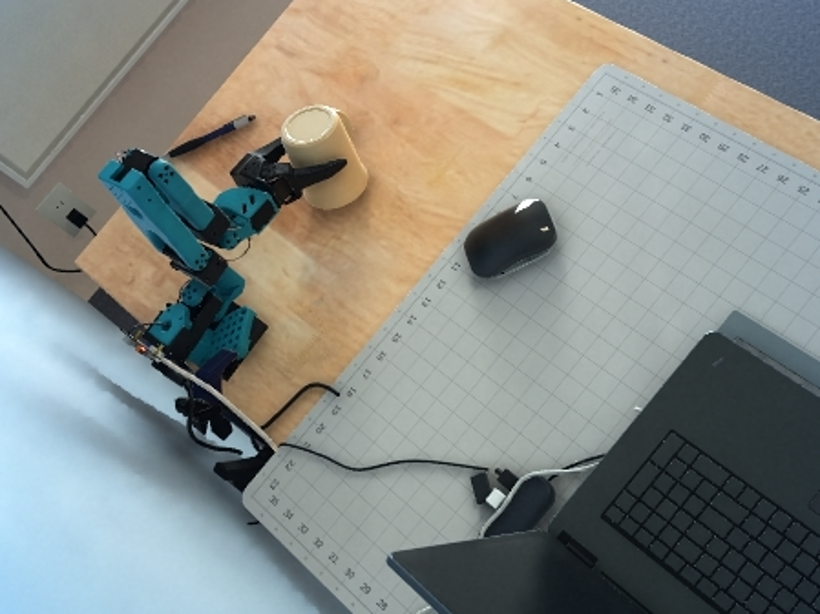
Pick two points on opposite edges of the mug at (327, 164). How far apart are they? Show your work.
Real span: about 11.6 cm
Opposite edges: (308, 108), (341, 206)
Span in the image = sqrt((341 - 308)^2 + (206 - 108)^2) = 103 px
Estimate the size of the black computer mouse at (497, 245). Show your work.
Real span: about 10.4 cm
Opposite edges: (467, 261), (553, 218)
Span in the image = sqrt((553 - 467)^2 + (261 - 218)^2) = 96 px
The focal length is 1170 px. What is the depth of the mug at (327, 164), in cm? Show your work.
Depth = focal length * real span / span in the image = 1170 * 11.6 / 103 = 131.8 cm
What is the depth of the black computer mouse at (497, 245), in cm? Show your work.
Depth = focal length * real span / span in the image = 1170 * 10.4 / 96 = 126.8 cm
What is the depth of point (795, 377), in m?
1.108
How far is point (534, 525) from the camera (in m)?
1.123
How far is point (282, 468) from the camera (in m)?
1.258
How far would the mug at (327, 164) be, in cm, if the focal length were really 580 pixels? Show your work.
Depth = focal length * real span / span in the image = 580 * 11.6 / 103 = 65.3 cm
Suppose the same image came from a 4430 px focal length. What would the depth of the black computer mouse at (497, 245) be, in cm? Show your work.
Depth = focal length * real span / span in the image = 4430 * 10.4 / 96 = 479.9 cm
